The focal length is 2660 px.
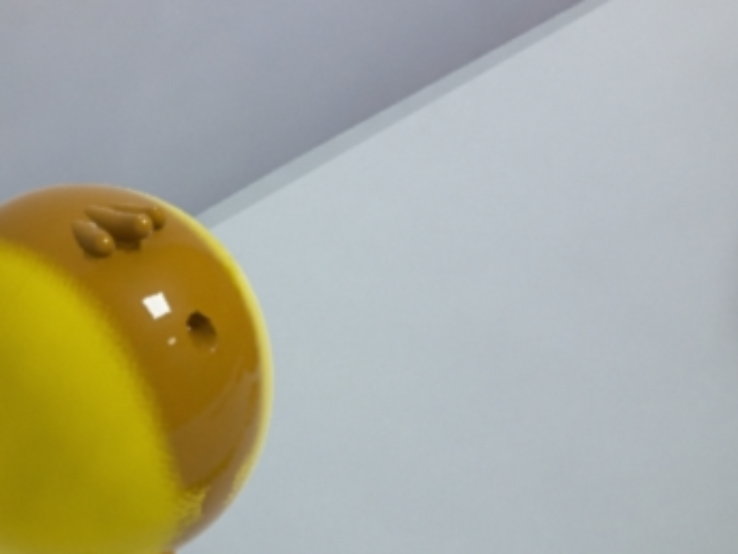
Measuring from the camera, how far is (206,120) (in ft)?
1.84

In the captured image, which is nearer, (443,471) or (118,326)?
(118,326)

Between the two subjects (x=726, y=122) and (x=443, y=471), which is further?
(x=726, y=122)

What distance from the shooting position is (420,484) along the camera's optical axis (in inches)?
19.68

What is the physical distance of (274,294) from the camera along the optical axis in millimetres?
546

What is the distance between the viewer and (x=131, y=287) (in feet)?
1.13

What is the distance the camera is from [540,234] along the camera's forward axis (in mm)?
573

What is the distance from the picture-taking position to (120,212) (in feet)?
1.15

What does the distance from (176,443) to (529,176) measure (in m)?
0.26

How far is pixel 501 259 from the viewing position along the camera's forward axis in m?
0.56

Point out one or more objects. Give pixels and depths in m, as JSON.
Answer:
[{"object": "yellow duck toy", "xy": [101, 343], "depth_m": 0.341}]

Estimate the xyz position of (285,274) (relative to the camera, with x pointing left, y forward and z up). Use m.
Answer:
(0.017, 0.552, 0.000)

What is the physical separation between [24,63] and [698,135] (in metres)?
0.18

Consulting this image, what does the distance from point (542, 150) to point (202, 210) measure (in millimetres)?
81

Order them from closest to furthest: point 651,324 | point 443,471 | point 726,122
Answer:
point 443,471
point 651,324
point 726,122

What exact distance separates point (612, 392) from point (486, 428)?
3.0 cm

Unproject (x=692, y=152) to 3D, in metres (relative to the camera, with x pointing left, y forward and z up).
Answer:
(-0.073, 0.606, 0.028)

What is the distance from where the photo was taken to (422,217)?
1.884 ft
